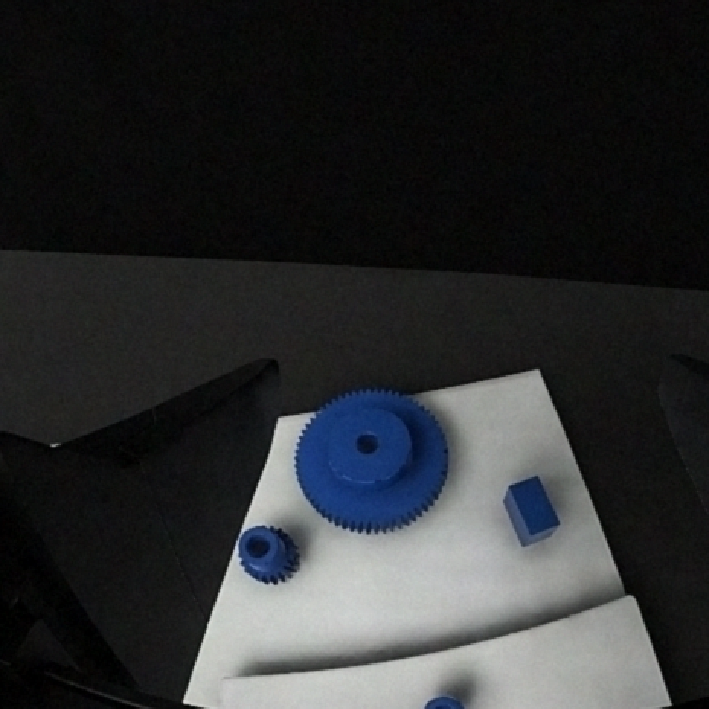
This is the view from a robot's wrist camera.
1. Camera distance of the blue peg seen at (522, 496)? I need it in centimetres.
17.2cm
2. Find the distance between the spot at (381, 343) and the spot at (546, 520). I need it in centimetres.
12.5cm
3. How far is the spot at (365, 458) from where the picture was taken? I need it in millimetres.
196mm
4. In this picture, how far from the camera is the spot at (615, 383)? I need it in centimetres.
22.8cm
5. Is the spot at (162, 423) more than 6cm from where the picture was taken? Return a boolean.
True
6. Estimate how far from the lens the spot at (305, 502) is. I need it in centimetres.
20.8cm
